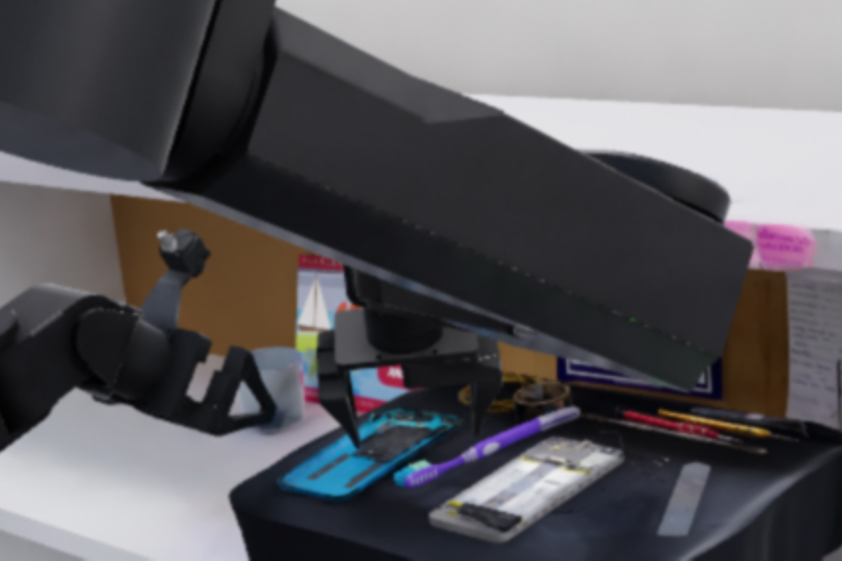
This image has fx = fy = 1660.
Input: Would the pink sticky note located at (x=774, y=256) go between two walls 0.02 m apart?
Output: no
